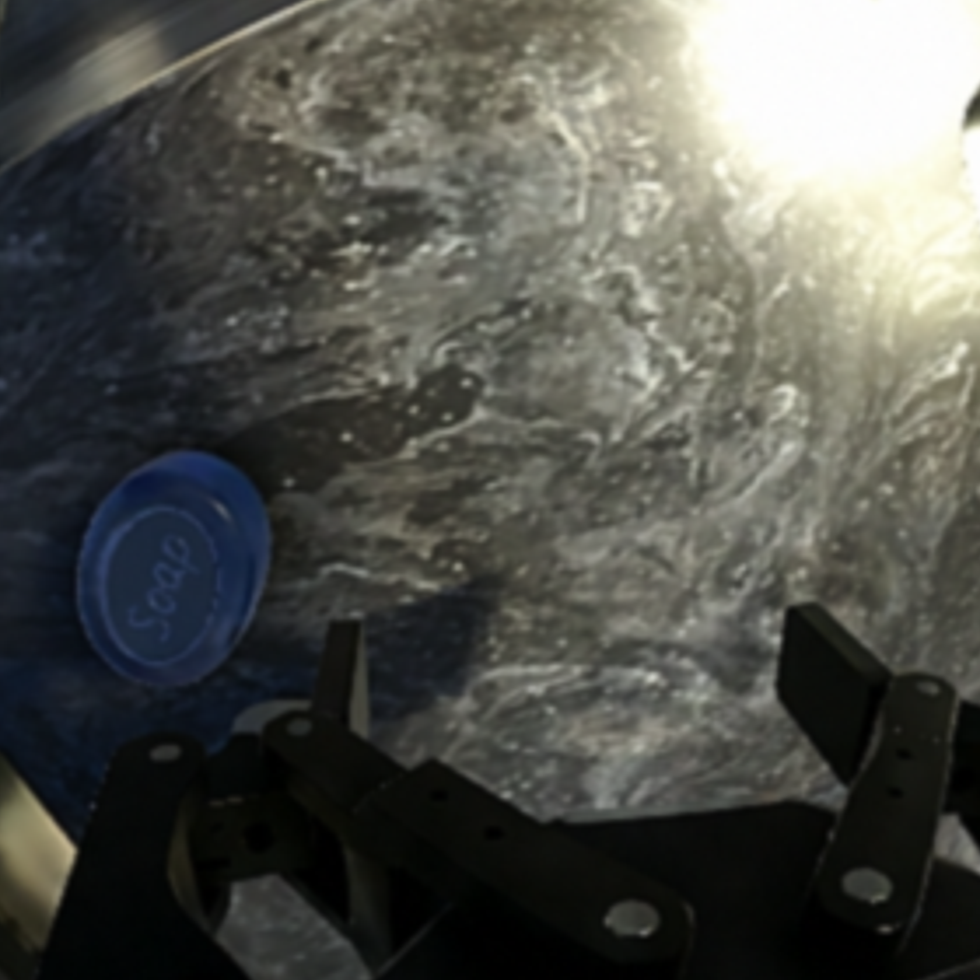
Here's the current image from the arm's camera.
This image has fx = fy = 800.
Q1. how wide the blue plastic lid near <155, 607> is in inches? Roughly is fine.
A1. Maybe 2 in.

Q2. What's the depth of the blue plastic lid near <155, 607> in this frame in inches? Roughly is fine.
A2. Roughly 9 in from the viewpoint.

